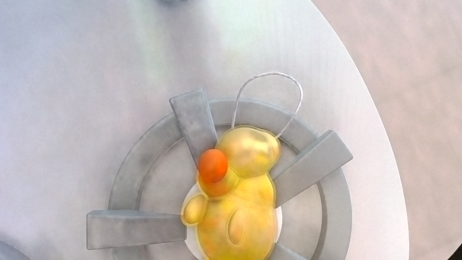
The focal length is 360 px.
sideways offset of the point at [353, 103] from fingertips:
0.072m to the right
the yellow toy at [225, 235] vertical offset from gripper line, gripper frame:
0.012m up
end effector to the yellow toy at [225, 235] axial:
0.007m
left or right from the gripper to the point at [307, 132]:
right
